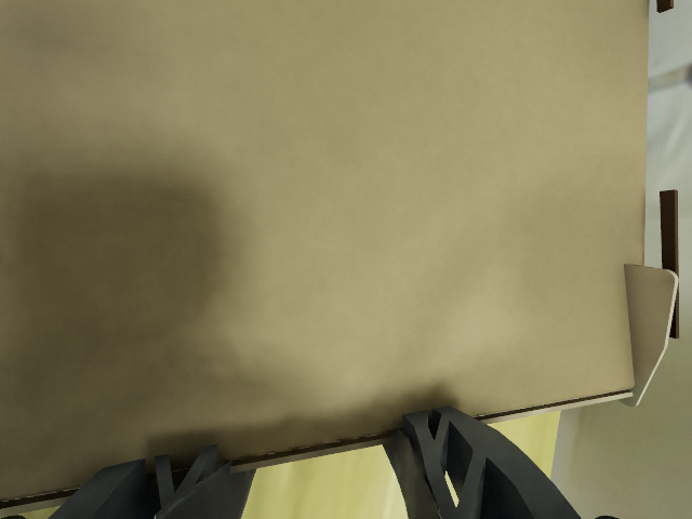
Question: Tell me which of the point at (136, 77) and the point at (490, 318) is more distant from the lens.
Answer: Farther: the point at (490, 318)

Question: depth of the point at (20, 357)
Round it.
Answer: That's 6 cm.

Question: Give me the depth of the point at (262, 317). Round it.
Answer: Roughly 8 cm.

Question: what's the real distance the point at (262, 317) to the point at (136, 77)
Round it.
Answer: Around 6 cm.

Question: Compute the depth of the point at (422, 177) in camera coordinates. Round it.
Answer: It's roughly 9 cm from the lens.

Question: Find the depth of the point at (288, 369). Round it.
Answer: Approximately 8 cm.

